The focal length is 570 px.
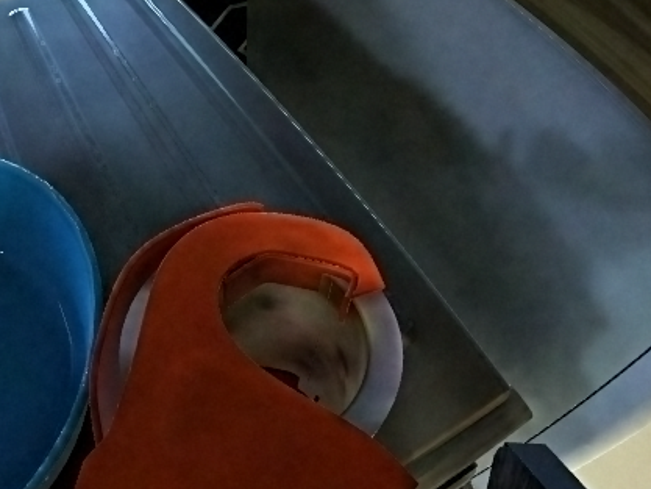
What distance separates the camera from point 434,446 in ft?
0.488

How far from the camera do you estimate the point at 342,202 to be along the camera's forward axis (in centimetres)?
19.4

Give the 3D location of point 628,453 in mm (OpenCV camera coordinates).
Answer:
(258, 168, 414)

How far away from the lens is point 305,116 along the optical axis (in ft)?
1.347

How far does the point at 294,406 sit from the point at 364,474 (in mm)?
15

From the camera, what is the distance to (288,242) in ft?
0.347

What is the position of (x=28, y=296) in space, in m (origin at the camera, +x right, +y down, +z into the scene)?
(-0.087, 0.015, 0.152)

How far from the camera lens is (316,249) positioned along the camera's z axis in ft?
0.347

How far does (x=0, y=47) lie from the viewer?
0.230 meters

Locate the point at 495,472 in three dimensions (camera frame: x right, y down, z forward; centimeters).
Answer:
(2.5, 3.1, 7.4)

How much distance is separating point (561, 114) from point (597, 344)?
0.095 metres

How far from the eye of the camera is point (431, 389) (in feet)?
0.517

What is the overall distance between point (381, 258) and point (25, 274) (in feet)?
0.361

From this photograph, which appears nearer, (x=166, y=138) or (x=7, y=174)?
(x=7, y=174)

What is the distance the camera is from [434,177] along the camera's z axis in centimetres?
29.5

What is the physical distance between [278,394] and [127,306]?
1.88 inches

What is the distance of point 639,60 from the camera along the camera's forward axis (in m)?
0.147

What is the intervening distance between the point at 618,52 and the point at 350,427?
0.457 feet

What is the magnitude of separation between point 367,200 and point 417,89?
10.4 cm
